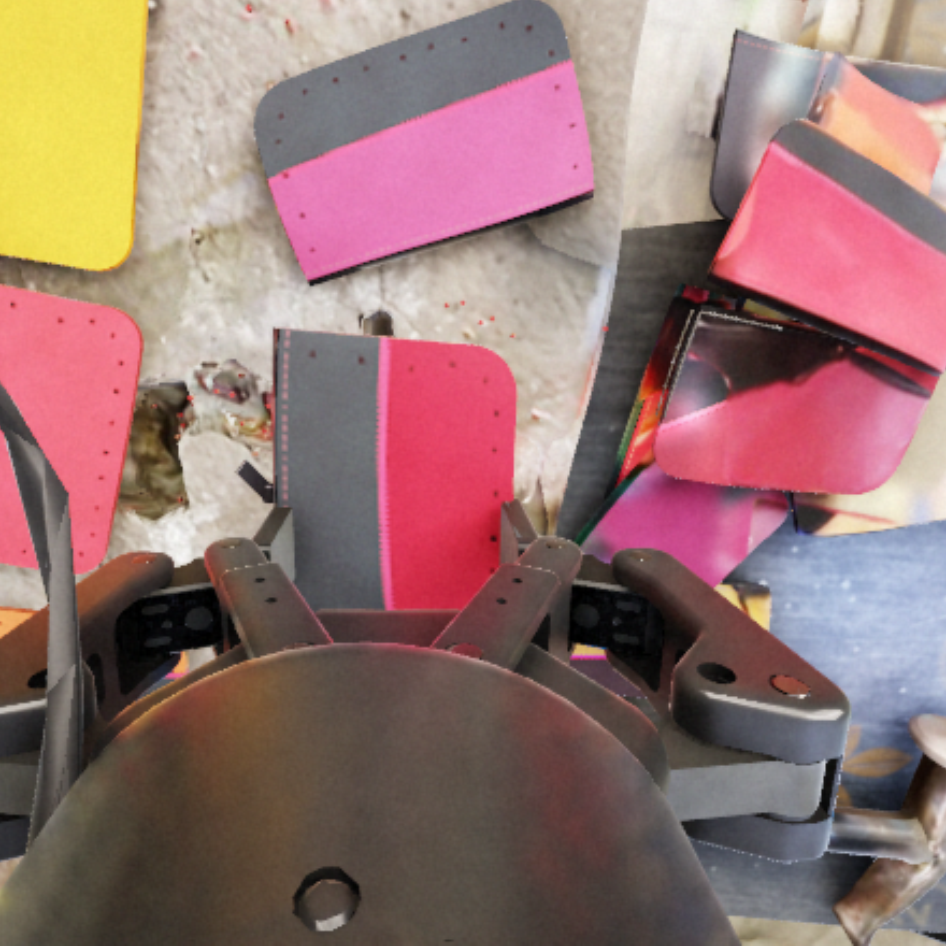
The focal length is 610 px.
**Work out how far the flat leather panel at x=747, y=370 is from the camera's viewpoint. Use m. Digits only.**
0.246

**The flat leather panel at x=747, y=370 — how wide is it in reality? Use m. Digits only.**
0.072

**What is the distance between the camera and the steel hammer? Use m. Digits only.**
0.323

